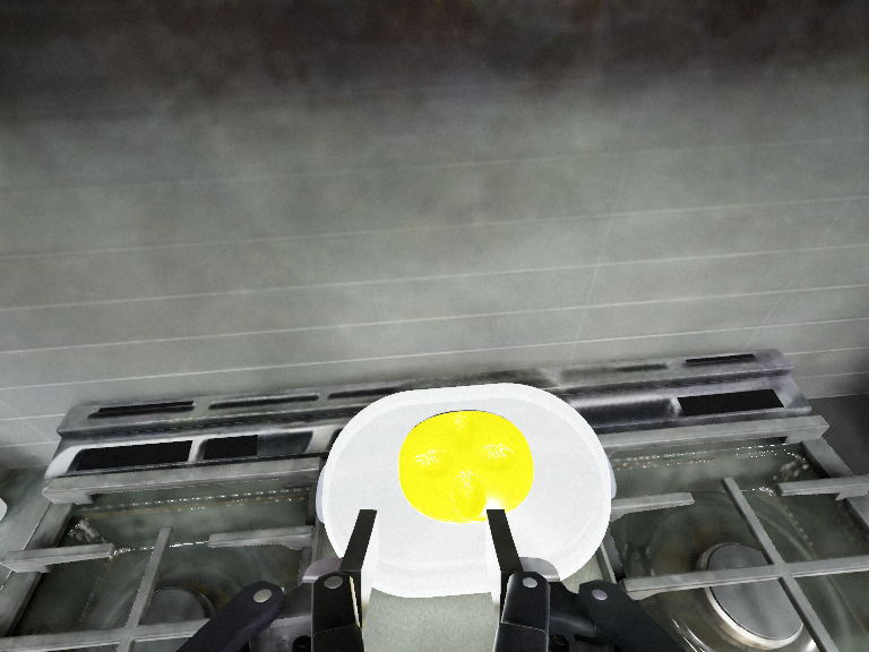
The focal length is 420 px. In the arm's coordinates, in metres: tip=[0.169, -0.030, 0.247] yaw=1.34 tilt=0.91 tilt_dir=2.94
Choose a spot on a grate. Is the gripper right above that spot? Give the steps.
Grate: pixel (840, 482)
Where the gripper would land: (441, 630)
Offset right in the picture ≈ 0.341 m
Offset up in the picture ≈ 0.100 m
Picture right, in the arm's axes = (cos(yaw), sin(yaw)) = (cos(1.34), sin(1.34)) = (0.229, 0.973)
Picture up, in the arm's axes = (-sin(yaw), cos(yaw)) = (-0.973, 0.229)
Move = offset right × picture right + offset up × picture up = 0.341 × (0.229, 0.973) + 0.100 × (-0.973, 0.229) = (-0.019, 0.355) m
Goal = tip + move = (0.169, -0.030) + (-0.019, 0.355) = (0.150, 0.325) m
Length of the move = √((-0.019)² + 0.355²) = 0.356 m
Lined up (within 0.02 m)? 0.356 ≥ 0.02, so no
